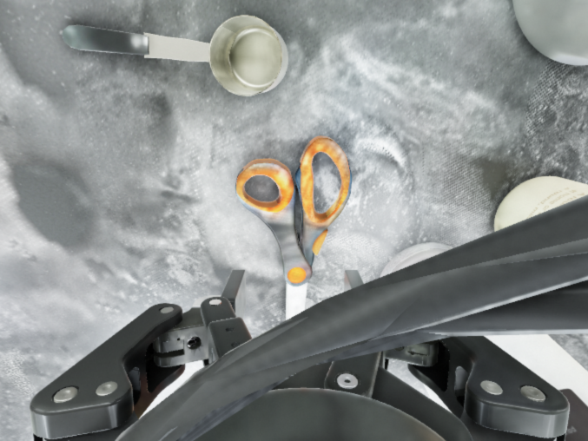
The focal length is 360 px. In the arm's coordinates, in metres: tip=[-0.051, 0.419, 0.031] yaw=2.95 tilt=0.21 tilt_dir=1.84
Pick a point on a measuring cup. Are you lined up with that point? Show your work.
Measuring cup: pixel (251, 61)
Going straight down, the gripper lands at: (285, 235)
Gap right in the picture: about -0.021 m
Gap up in the picture: about 0.116 m
Picture right, in the arm's axes = (cos(yaw), sin(yaw)) = (cos(2.95), sin(2.95)) = (-0.982, 0.190)
Picture up, in the arm's axes = (-sin(yaw), cos(yaw)) = (-0.190, -0.982)
Move = gap right * picture right + gap up * picture up = -0.021 * (-0.982, 0.190) + 0.116 * (-0.190, -0.982) = (-0.001, -0.118) m
Target = tip + move = (-0.051, 0.419) + (-0.001, -0.118) = (-0.052, 0.301) m
Length of the move = sqrt((-0.001)^2 + (-0.118)^2) = 0.118 m
Lined up (within 0.02 m)? 0.118 >= 0.02, so no
